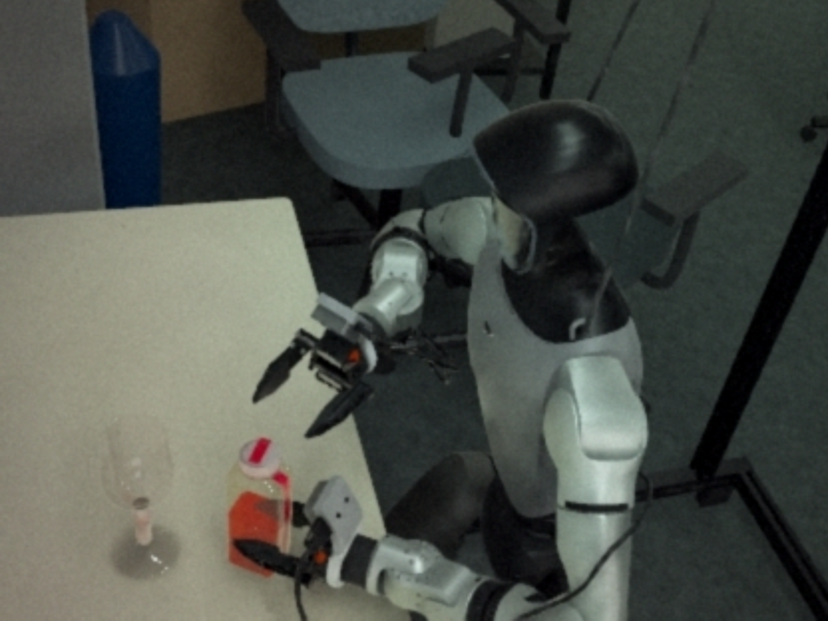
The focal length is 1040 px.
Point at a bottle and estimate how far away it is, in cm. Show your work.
Location: (261, 516)
Edges: (226, 518), (290, 518)
Size in pixels = 290 - 226 = 64 px
Physical size: about 6.1 cm
Depth = focal length * physical size / size in pixels = 1040 * 6.1 / 64 = 99.1 cm
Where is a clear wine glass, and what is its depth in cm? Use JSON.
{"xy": [144, 448], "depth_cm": 99.5}
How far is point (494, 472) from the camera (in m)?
1.330
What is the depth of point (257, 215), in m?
1.509
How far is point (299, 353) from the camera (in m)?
1.061
